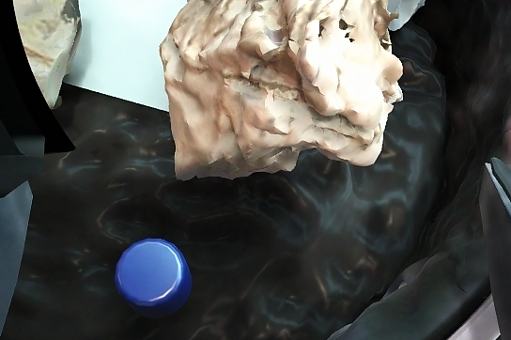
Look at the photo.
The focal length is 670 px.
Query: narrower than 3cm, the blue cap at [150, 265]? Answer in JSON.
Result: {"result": true}
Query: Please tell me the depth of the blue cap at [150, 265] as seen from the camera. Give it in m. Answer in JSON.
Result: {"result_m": 0.166}
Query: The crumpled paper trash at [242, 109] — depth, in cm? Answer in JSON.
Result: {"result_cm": 14.1}
